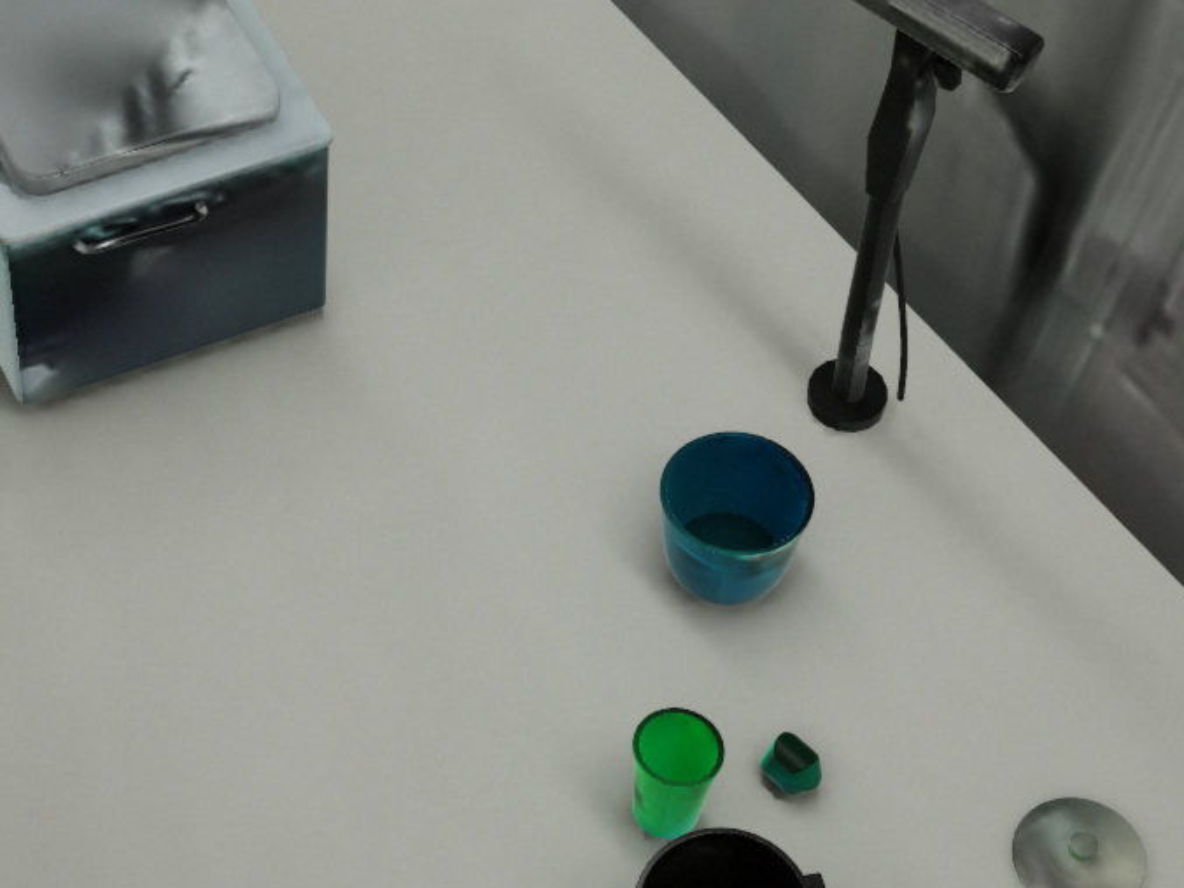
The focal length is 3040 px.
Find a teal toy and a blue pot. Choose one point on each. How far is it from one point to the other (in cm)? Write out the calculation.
Teal toy: at (801, 769), depth: about 202.9 cm
Blue pot: at (732, 543), depth: about 217.5 cm
Offset in the image plane: about 15.0 cm
Depth offset = 217.5 - 202.9 = 14.6 cm
Distance = sqrt(offset in the image plane^2 + depth offset^2) = sqrt(15.0^2 + 14.6^2) = 20.9 cm
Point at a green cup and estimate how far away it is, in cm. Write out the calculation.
Pixel: (678, 769)
Edges: (634, 773), (717, 773)
Size in the image = 717 - 634 = 83 px
Actual size: about 5.7 cm
Distance from the camera = focal length * actual size / size in the image = 3040 * 5.7 / 83 = 208.8 cm
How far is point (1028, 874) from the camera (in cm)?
202.5
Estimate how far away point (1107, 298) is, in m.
2.33
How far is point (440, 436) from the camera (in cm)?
221.5
